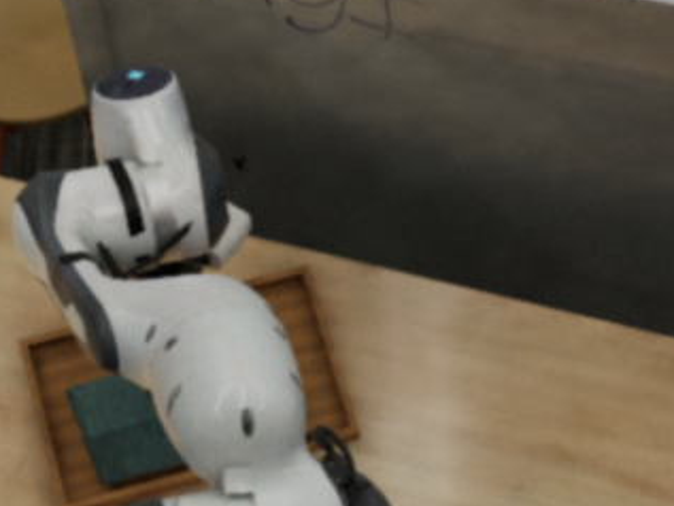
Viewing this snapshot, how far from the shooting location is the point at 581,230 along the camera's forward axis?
7.063ft

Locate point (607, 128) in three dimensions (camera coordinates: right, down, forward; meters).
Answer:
(0.271, -0.125, 1.912)

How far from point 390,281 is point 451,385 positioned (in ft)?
0.430

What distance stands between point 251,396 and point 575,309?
1.111 metres

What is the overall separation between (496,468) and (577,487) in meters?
0.083

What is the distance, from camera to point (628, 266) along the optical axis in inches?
87.22

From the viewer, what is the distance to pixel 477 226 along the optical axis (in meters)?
2.209

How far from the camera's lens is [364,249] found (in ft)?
7.727

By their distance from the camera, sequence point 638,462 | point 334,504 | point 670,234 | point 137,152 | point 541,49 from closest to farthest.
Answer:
point 334,504, point 137,152, point 541,49, point 638,462, point 670,234

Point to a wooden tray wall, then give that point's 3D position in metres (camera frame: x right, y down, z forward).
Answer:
(319, 322), at (-0.018, 0.071, 1.950)

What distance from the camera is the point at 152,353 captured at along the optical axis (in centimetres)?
140.3

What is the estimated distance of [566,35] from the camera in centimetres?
176.1

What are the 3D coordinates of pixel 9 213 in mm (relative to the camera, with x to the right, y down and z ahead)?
(-350, -42, 2017)

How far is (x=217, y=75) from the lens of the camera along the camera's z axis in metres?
2.004

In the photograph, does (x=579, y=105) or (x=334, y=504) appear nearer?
(x=334, y=504)

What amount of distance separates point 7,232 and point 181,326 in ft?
2.190

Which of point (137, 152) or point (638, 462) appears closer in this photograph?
point (137, 152)

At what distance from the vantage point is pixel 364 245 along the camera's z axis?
2342 mm
